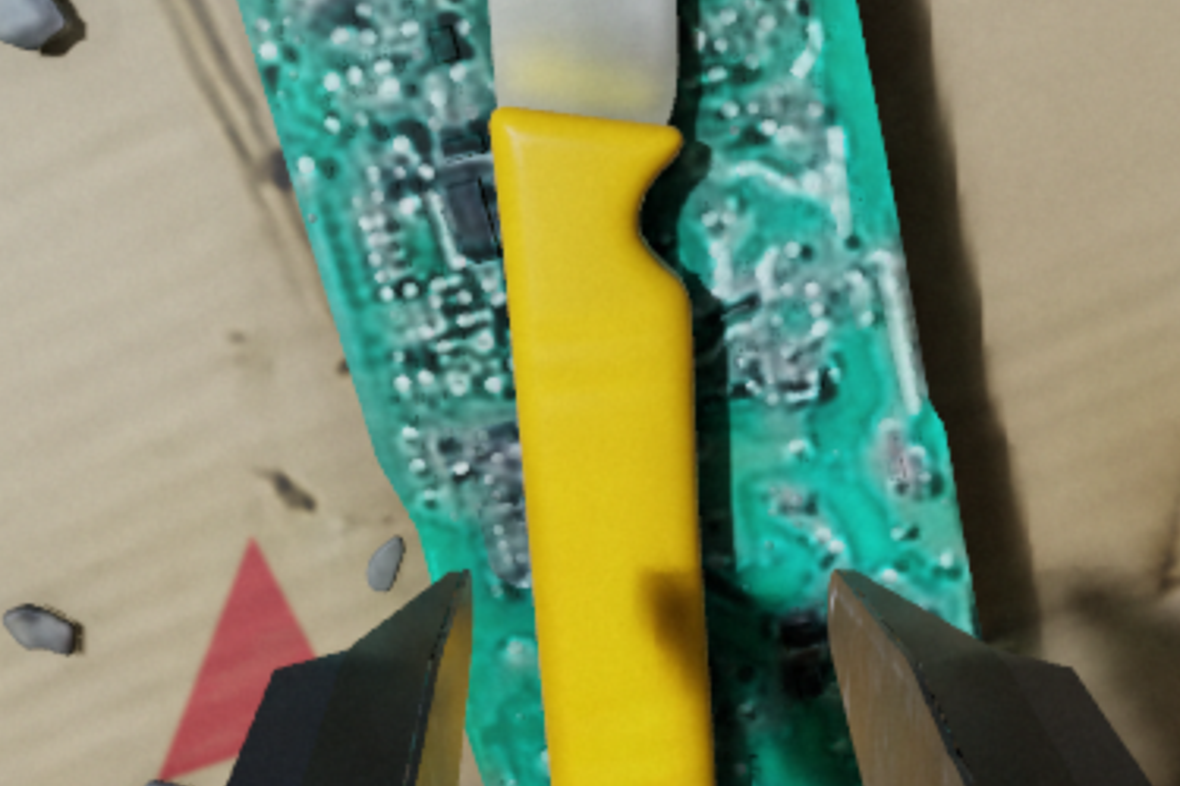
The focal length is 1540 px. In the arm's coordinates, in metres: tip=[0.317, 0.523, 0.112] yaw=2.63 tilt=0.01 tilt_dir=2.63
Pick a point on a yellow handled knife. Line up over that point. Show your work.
Yellow handled knife: pixel (590, 33)
Where the gripper would land: (633, 479)
Gap right in the picture ≈ -0.006 m
Gap up in the picture ≈ 0.051 m
Picture right, in the arm's axes = (cos(yaw), sin(yaw)) = (cos(2.63), sin(2.63)) = (-0.872, 0.490)
Picture up, in the arm's axes = (-sin(yaw), cos(yaw)) = (-0.490, -0.872)
Move = gap right × picture right + gap up × picture up = -0.006 × (-0.872, 0.490) + 0.051 × (-0.490, -0.872) = (-0.020, -0.047) m
Goal = tip + move = (0.317, 0.523) + (-0.020, -0.047) = (0.297, 0.476) m
Distance to move = √((-0.020)² + (-0.047)²) = 0.051 m
Lined up before moving (within 0.02 m)? 0.051 ≥ 0.02, so no
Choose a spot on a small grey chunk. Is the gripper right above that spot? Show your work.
Small grey chunk: pixel (29, 1)
Where the gripper would land: (633, 479)
Gap right in the picture ≈ -0.078 m
Gap up in the picture ≈ 0.053 m
Picture right, in the arm's axes = (cos(yaw), sin(yaw)) = (cos(2.63), sin(2.63)) = (-0.872, 0.490)
Picture up, in the arm's axes = (-sin(yaw), cos(yaw)) = (-0.490, -0.872)
Move = gap right × picture right + gap up × picture up = -0.078 × (-0.872, 0.490) + 0.053 × (-0.490, -0.872) = (0.042, -0.084) m
Goal = tip + move = (0.317, 0.523) + (0.042, -0.084) = (0.359, 0.439) m
Distance to move = √(0.042² + (-0.084)²) = 0.094 m
Lined up (within 0.02 m)? 0.094 ≥ 0.02, so no
